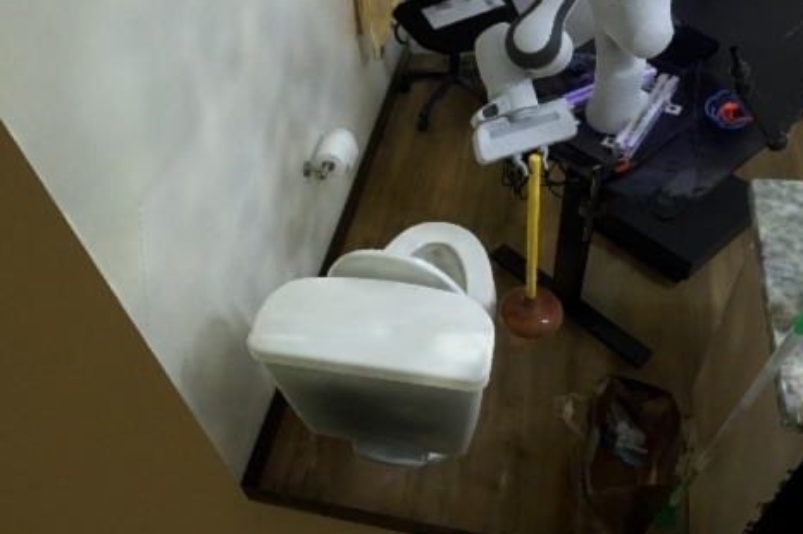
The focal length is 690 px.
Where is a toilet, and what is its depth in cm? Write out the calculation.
Pixel: (355, 402)
Edges: (294, 409), (473, 432)
Apparent span = sqrt((473 - 294)^2 + (432 - 409)^2) = 180 px
True span: about 40.1 cm
Depth = focal length * true span / apparent span = 690 * 40.1 / 180 = 153.7 cm
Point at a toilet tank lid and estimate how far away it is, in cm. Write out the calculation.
Pixel: (424, 333)
Edges: (258, 311), (494, 345)
Apparent span = sqrt((494 - 258)^2 + (345 - 311)^2) = 238 px
True span: about 48.1 cm
Depth = focal length * true span / apparent span = 690 * 48.1 / 238 = 139.4 cm
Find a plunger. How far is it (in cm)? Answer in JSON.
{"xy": [524, 312], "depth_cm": 166.7}
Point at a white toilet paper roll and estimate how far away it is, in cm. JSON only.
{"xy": [335, 143], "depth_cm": 220.7}
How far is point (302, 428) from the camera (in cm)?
215.7
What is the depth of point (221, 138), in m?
1.646
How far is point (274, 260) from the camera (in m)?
2.034
